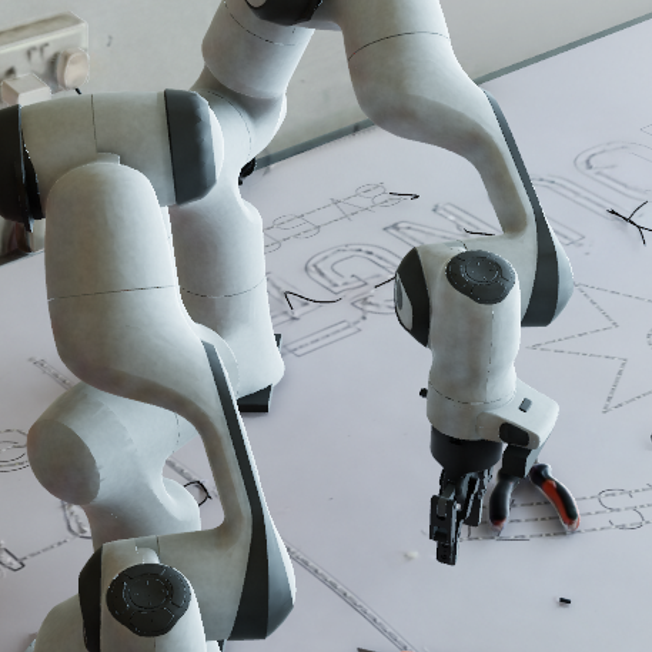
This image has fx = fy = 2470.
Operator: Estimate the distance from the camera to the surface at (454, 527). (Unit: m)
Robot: about 2.53 metres
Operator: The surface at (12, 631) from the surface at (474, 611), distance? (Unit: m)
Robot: about 0.51 metres
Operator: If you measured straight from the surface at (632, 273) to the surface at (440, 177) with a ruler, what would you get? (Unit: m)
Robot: about 0.39 metres
